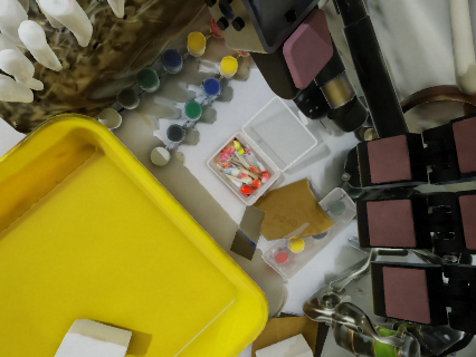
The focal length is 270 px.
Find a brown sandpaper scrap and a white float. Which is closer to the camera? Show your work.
Brown sandpaper scrap: at (302, 206), depth ≈ 31.5 cm
White float: at (18, 68), depth ≈ 17.1 cm
Comparison: 17.1 < 31.5
Closer to the camera: white float
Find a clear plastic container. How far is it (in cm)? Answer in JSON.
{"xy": [289, 259], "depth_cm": 31.1}
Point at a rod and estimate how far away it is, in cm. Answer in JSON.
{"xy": [473, 88], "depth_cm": 25.0}
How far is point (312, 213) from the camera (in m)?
0.313
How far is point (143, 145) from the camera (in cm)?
28.9
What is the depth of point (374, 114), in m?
0.269
